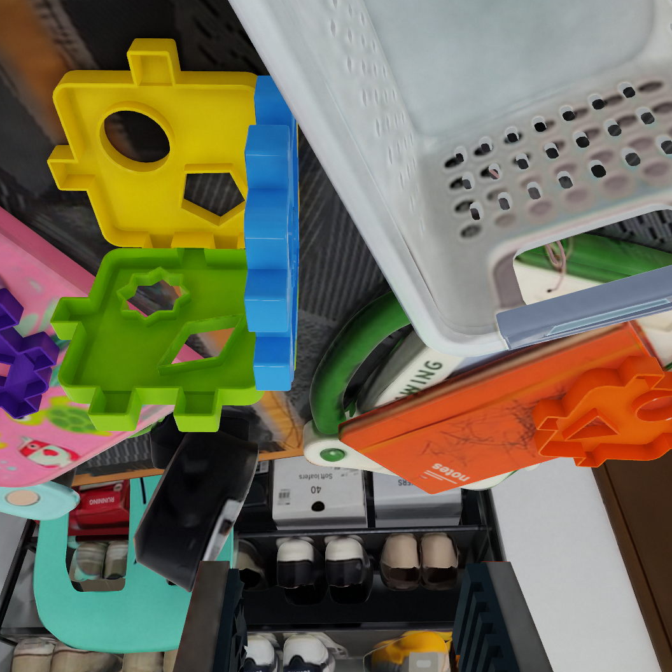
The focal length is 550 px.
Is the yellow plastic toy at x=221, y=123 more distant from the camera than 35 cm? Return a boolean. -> False
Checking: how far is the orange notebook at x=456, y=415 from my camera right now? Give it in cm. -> About 39.1 cm
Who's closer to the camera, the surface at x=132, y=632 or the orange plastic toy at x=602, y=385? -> The orange plastic toy at x=602, y=385
